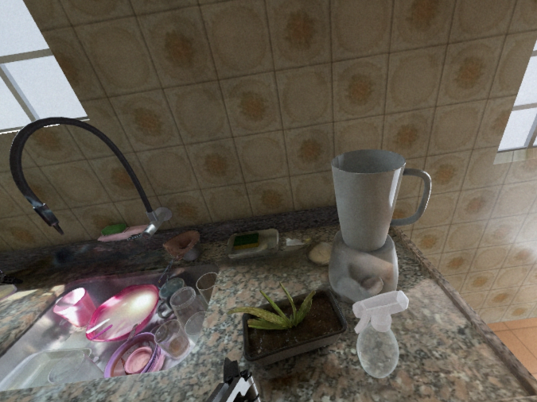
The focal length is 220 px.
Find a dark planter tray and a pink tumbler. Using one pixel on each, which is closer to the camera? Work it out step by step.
Dark planter tray: at (283, 338), depth ≈ 42.7 cm
Pink tumbler: at (82, 309), depth ≈ 69.6 cm
Compare the depths: 42.7 < 69.6
Closer: dark planter tray
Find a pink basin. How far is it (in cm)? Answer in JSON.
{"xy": [145, 299], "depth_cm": 71.4}
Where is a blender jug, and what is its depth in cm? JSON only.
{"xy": [359, 195], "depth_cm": 38.7}
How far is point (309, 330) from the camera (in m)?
0.434
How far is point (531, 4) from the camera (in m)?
0.531
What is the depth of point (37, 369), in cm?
61.6
